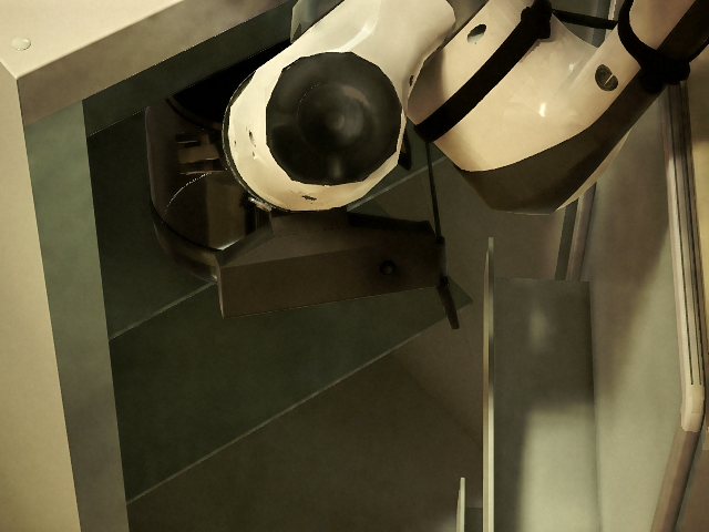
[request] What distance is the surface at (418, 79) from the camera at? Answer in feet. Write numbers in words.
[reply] four feet
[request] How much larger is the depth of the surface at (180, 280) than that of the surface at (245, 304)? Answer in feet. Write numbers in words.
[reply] one foot
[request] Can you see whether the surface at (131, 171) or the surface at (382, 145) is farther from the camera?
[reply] the surface at (131, 171)
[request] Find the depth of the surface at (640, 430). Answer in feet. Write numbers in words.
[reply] four feet
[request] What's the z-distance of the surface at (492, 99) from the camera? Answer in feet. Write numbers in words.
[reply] four feet
